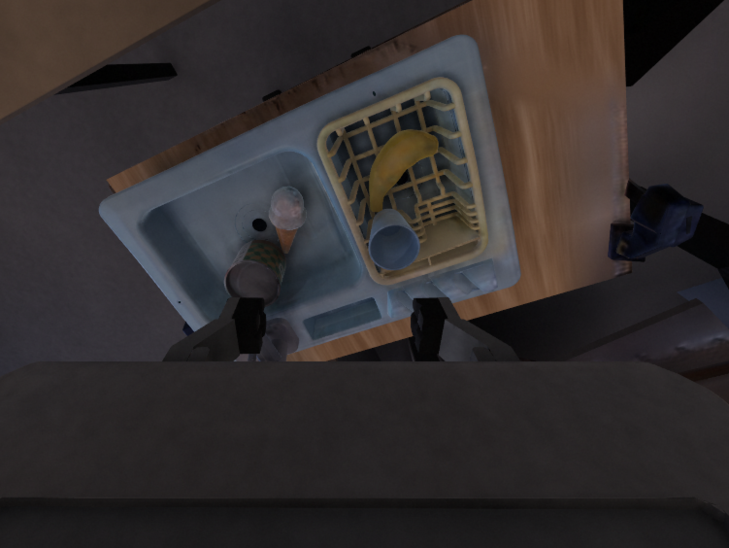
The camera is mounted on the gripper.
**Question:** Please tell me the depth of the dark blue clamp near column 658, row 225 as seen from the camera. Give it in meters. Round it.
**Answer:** 0.40 metres

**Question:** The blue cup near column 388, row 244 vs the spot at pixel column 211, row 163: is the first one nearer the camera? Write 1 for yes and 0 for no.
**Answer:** 0

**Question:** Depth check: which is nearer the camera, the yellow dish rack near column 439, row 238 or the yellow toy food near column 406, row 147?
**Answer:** The yellow toy food

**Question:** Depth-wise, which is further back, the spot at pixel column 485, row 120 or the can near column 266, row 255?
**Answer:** The can near column 266, row 255

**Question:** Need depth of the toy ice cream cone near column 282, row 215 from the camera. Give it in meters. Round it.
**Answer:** 0.36 metres

